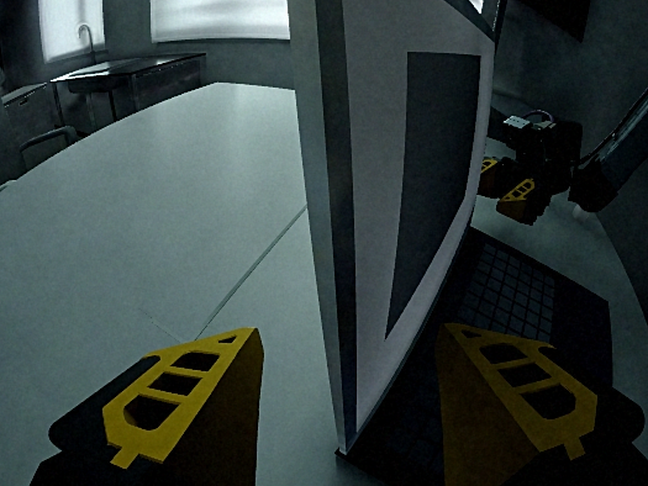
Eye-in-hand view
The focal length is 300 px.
Measured from the camera, the spot at (300,385) is 22.0 centimeters away.
Depth comparison of the spot at (56,244) and the spot at (74,156): the farther is the spot at (74,156).
From where the picture was taken, the spot at (47,291) is about 23.9 centimeters away.
By my estimate, the spot at (433,434) is 18.3 centimeters from the camera.
By my estimate, the spot at (114,223) is 33.6 centimeters from the camera.
The depth of the spot at (547,288) is 30.3 centimeters.
